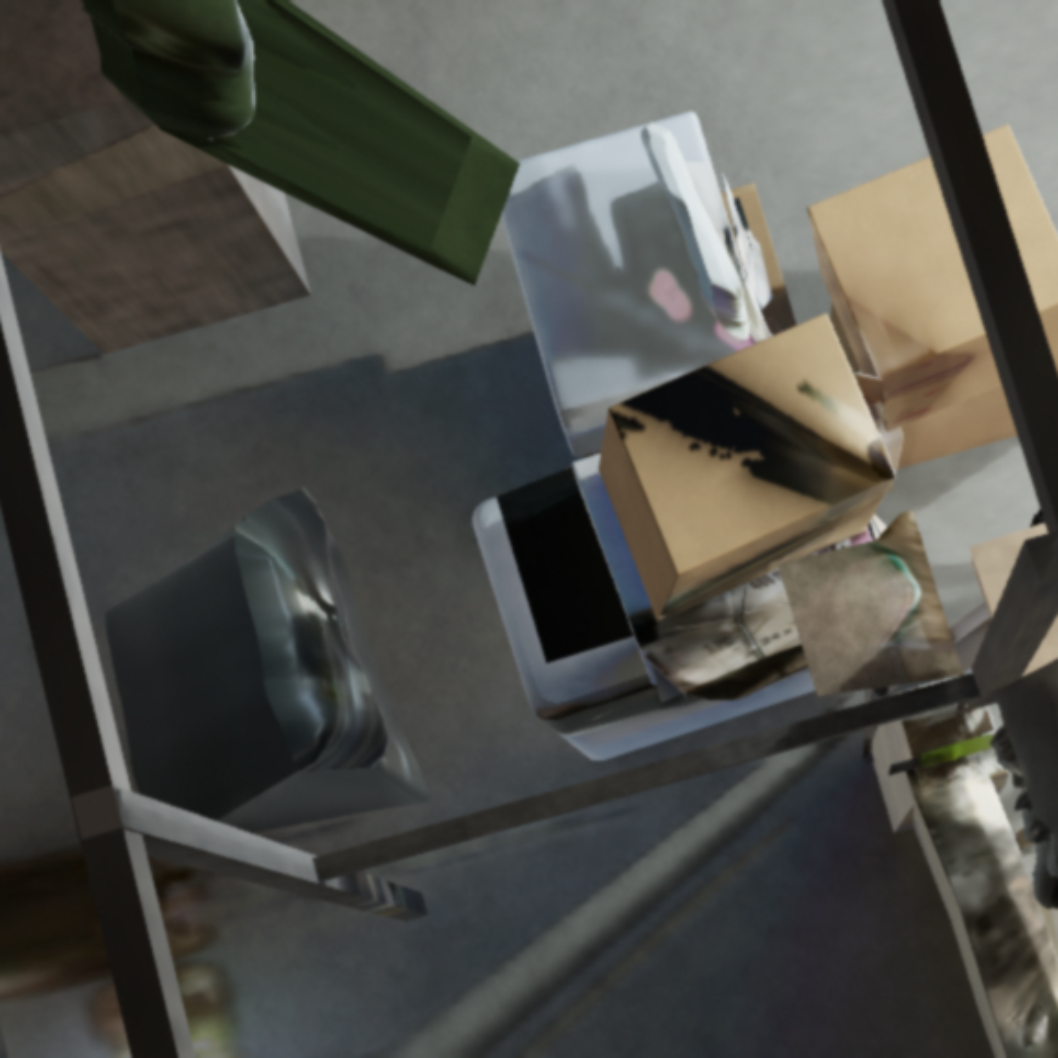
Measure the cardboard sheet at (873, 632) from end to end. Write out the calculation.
True size ≈ 23.1 cm
Edges: (847, 547), (890, 686)
Apparent size = √((890 − 847)² + (686 − 547)²) = 145 px
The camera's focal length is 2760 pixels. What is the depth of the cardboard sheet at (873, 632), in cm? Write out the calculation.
Distance from the camera = focal length × true size / apparent size = 2760 × 23.1 / 145 = 439.7 cm
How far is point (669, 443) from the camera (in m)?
4.303
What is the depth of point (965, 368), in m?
4.930
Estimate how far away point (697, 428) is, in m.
4.311
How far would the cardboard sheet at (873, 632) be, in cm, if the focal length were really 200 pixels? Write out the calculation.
Distance from the camera = focal length × true size / apparent size = 200 × 23.1 / 145 = 31.9 cm
